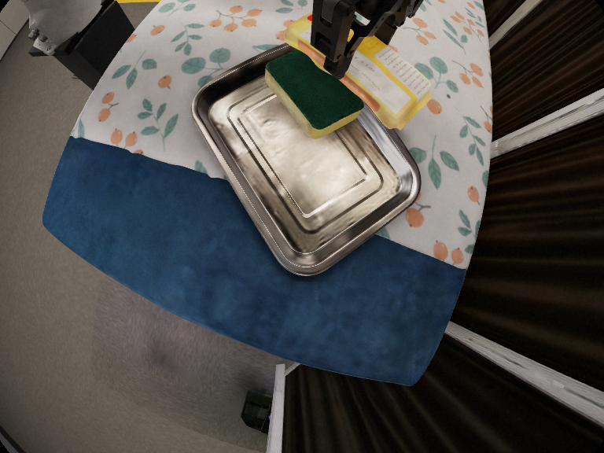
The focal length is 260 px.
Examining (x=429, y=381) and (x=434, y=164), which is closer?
(x=434, y=164)

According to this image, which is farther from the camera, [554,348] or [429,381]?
[429,381]

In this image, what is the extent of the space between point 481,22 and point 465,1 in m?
0.069

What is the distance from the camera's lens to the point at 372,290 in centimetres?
27.3

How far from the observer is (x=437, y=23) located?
12.29 inches

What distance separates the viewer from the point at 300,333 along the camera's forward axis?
0.265m

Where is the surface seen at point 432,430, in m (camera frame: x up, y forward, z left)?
(-0.320, 0.272, -0.205)

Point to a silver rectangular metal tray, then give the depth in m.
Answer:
(314, 178), 0.272 m

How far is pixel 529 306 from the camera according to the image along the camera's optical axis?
0.280 meters

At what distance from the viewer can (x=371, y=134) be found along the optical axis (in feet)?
0.919

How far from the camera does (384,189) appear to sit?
0.278 meters

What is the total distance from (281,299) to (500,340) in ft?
1.255

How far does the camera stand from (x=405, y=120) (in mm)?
214

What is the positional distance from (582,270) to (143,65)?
0.695 meters

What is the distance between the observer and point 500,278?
37.2 centimetres

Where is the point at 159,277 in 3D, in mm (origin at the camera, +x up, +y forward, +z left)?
(-58, 257, 163)

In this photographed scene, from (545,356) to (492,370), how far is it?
3.68 inches

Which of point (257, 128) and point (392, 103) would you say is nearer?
point (392, 103)
